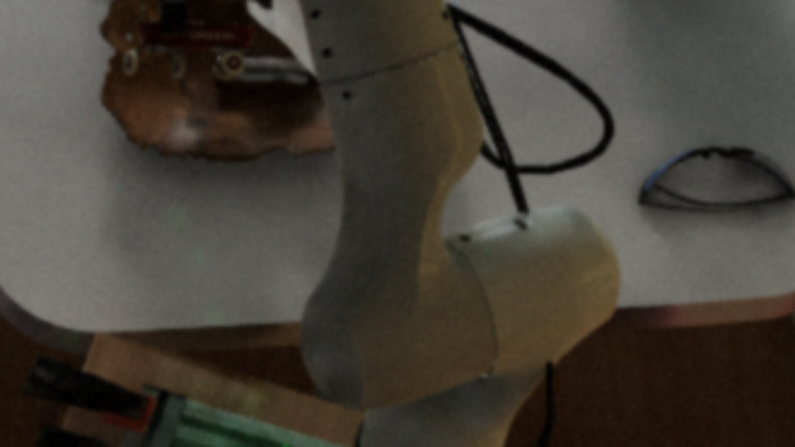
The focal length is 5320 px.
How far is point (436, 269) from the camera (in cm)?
395.4
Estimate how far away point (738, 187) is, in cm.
459.2
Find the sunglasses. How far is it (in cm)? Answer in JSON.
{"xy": [747, 155], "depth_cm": 459.2}
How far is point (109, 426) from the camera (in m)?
4.386
